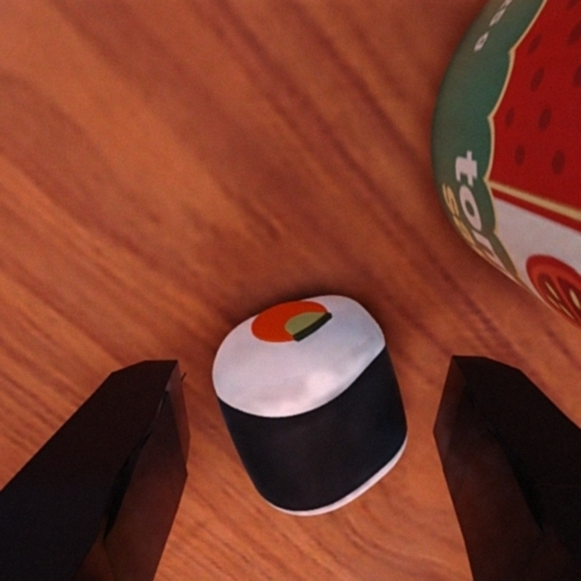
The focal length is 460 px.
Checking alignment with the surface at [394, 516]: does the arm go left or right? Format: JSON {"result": "right"}
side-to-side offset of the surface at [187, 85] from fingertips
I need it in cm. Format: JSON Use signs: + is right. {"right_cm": -2.4}
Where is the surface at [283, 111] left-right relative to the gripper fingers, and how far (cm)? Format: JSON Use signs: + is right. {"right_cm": -0.6}
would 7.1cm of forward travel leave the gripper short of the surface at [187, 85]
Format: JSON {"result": false}
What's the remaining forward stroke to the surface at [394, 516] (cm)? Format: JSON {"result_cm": 0.7}
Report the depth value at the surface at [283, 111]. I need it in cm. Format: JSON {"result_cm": 9.1}
